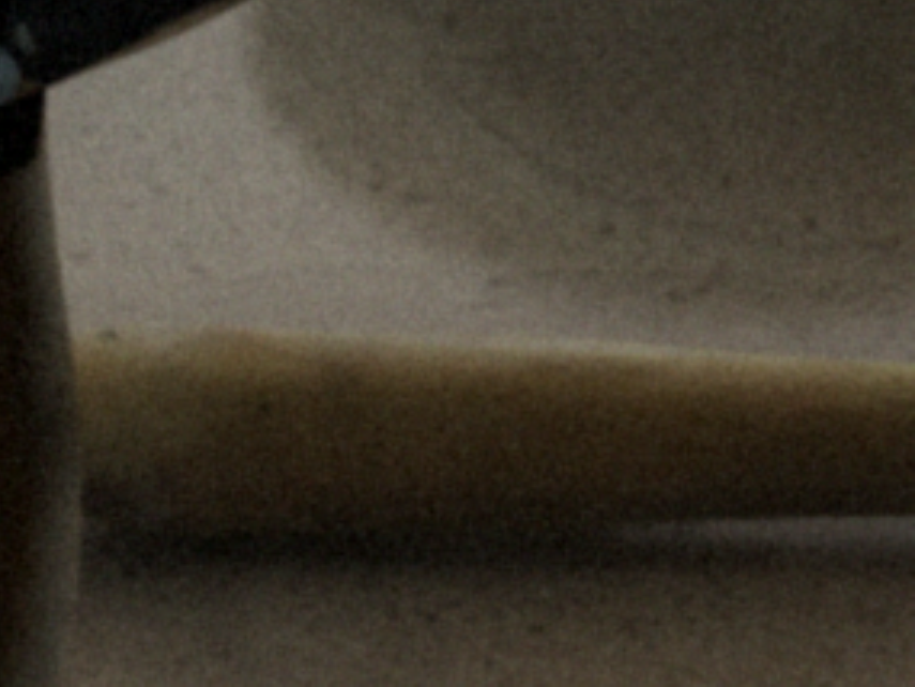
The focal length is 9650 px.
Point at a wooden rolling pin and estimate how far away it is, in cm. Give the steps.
Location: (463, 412)
Edges: (492, 337), (492, 526)
Span in pixels = 526 - 337 = 189 px
Real span ≈ 3.4 cm
Distance from the camera = focal length * real span / span in pixels = 9650 * 3.4 / 189 = 173.6 cm
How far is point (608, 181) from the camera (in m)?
1.847
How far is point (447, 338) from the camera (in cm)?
173.2
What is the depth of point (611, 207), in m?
1.840
